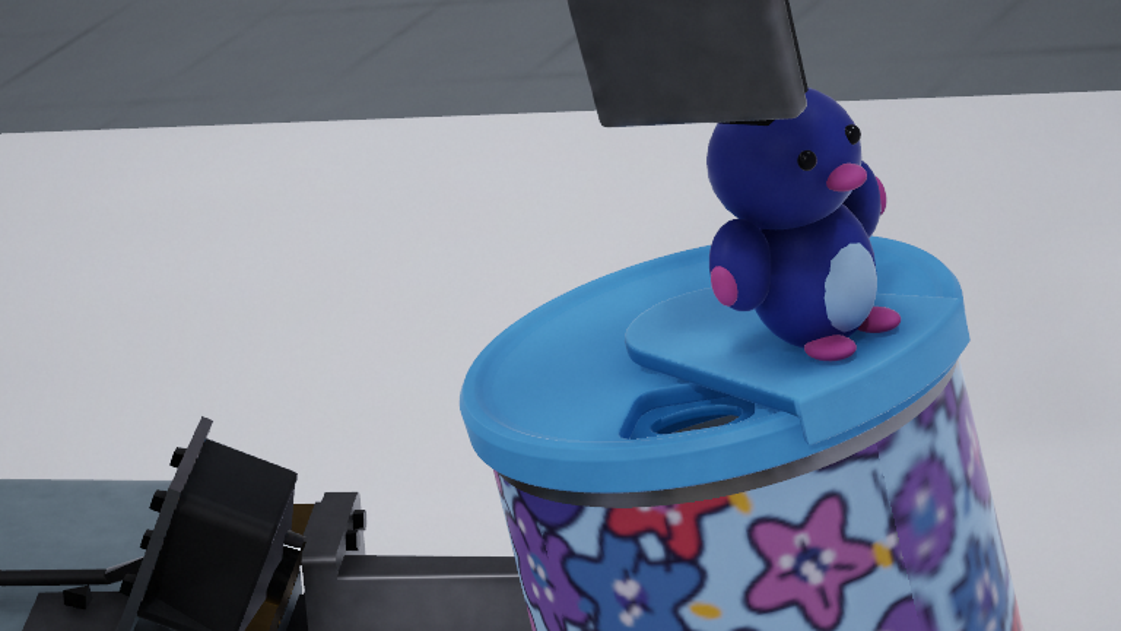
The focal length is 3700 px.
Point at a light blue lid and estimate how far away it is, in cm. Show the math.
Position in the image: (796, 322)
Edge pixels: (497, 471), (878, 222)
Span in pixels = √((878 − 497)² + (471 − 222)²) = 455 px
True span ≈ 6.8 cm
Depth = focal length × true span ÷ span in pixels = 3700 × 6.8 ÷ 455 = 55.3 cm
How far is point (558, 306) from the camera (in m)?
0.596
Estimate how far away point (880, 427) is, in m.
0.543
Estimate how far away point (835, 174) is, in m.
0.528
